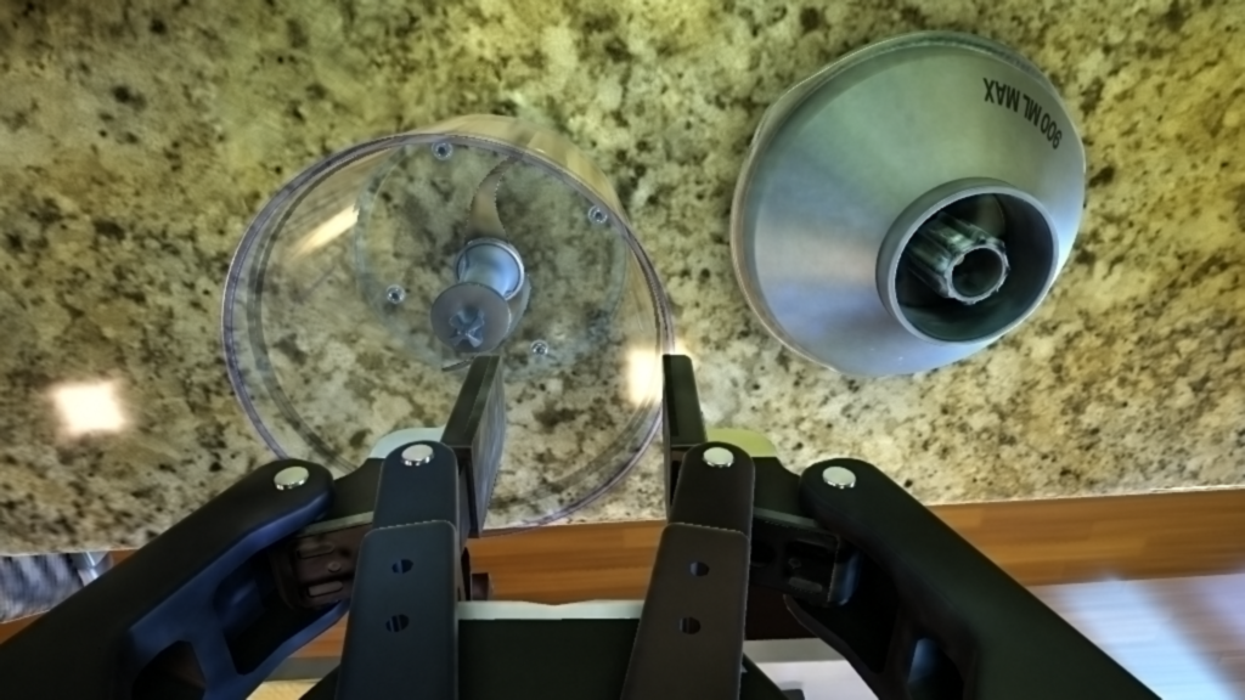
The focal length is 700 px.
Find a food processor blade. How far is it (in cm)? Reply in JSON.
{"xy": [484, 271], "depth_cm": 26.3}
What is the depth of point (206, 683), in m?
0.096
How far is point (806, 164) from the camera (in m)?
0.248
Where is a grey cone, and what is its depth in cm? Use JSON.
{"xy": [890, 253], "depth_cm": 22.6}
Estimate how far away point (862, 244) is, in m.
0.238
